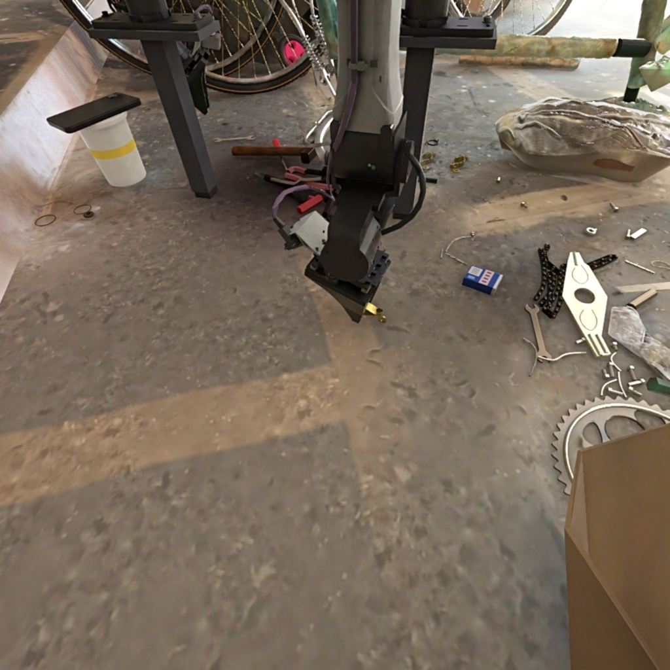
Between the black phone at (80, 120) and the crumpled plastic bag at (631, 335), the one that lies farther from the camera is the black phone.
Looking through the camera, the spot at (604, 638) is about 0.260 m away.
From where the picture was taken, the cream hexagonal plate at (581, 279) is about 0.656 m away.
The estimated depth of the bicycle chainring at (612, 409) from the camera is 0.509 m.
